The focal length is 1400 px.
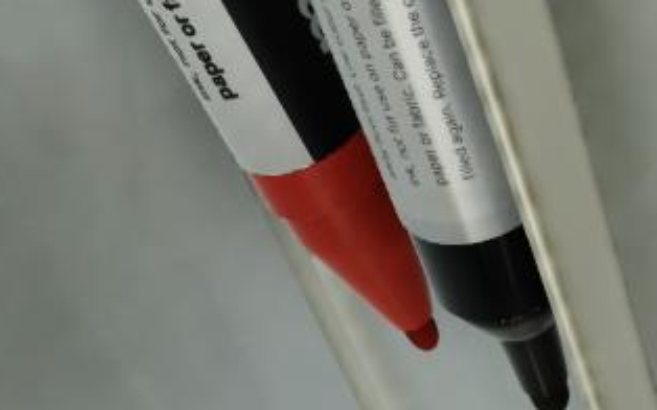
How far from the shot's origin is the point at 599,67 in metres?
0.235

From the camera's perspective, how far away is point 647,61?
244 mm

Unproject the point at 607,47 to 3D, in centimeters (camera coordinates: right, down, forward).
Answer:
(4.8, -2.7, 23.5)

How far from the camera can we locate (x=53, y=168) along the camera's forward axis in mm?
153

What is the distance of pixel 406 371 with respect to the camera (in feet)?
0.630

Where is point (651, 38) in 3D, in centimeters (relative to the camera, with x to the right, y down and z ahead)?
(5.7, -2.9, 24.3)

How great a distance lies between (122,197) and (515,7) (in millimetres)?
67

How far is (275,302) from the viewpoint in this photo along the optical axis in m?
0.183

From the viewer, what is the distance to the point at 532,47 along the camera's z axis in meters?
0.111

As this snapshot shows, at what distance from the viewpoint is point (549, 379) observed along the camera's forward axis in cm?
14.1

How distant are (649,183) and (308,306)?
9.5 cm

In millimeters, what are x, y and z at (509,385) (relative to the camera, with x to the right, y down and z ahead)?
(22, 22, 173)

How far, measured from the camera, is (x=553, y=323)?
0.138 meters

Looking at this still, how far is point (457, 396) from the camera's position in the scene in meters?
0.186
